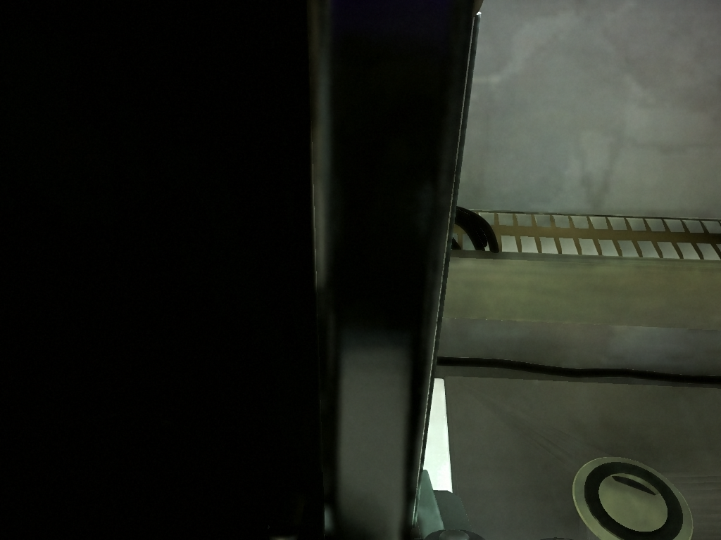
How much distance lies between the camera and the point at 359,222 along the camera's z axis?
0.239ft

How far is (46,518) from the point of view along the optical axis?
0.195 m

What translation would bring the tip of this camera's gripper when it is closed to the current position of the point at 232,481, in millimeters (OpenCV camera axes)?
(-46, 13, 55)

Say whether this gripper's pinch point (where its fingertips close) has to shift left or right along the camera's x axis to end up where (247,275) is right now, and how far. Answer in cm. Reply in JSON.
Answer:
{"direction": "left", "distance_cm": 3.4}

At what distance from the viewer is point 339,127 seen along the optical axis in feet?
0.215

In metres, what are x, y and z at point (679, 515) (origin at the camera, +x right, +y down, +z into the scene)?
(0.208, 0.160, 0.389)

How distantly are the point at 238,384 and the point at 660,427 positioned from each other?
370 mm

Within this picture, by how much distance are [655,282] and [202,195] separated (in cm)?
31.7

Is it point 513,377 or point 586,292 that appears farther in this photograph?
point 513,377

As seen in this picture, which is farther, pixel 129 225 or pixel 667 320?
pixel 667 320

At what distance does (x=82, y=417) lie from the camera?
0.752 ft

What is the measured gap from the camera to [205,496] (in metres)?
0.202

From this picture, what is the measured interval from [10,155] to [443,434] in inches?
8.26

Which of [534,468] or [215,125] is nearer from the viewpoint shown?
[215,125]

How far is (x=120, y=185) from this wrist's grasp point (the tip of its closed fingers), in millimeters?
116

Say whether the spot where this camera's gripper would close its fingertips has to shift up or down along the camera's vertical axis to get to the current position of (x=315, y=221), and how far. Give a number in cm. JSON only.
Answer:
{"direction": "up", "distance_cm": 6.6}

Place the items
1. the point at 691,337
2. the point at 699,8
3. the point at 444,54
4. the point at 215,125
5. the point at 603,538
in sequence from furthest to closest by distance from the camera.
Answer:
the point at 691,337 → the point at 603,538 → the point at 699,8 → the point at 215,125 → the point at 444,54

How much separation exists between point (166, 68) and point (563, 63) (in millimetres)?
292

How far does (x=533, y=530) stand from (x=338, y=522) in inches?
12.58

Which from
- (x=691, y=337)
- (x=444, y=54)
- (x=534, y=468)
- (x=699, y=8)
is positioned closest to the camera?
(x=444, y=54)

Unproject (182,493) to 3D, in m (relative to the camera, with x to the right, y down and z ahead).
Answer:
(-0.060, 0.076, 0.203)

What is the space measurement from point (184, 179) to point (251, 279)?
1.33 inches

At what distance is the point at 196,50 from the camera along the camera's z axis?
0.463 feet

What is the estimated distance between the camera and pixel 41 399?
0.228 m

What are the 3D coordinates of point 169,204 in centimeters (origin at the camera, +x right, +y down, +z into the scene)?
(-5.6, -1.9, 17.6)

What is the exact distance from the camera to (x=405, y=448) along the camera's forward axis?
0.098 meters

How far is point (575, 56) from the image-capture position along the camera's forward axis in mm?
368
